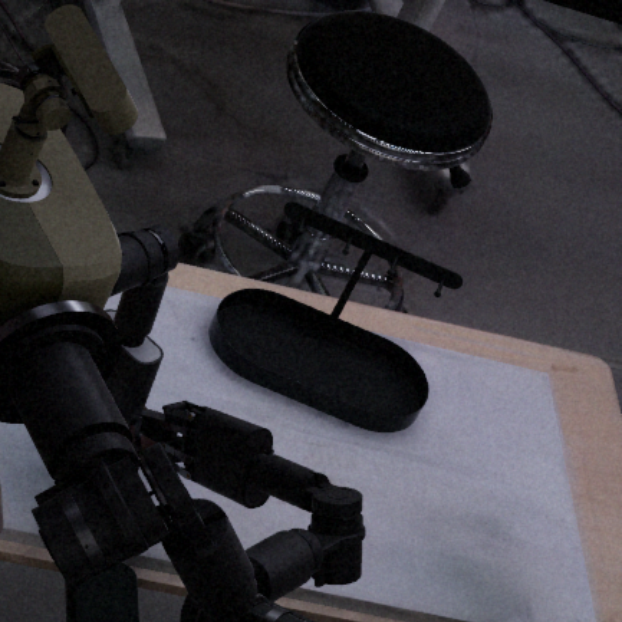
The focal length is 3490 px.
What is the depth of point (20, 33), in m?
5.939
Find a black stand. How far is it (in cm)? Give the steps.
Pixel: (336, 382)
Edges: (300, 402), (373, 237)
Apparent span = √((373 - 300)² + (402 - 237)²) = 180 px
Actual span ≈ 23.1 cm
Depth = focal length × actual span / apparent span = 3490 × 23.1 / 180 = 447.9 cm
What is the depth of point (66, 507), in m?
3.464
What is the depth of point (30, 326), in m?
3.553
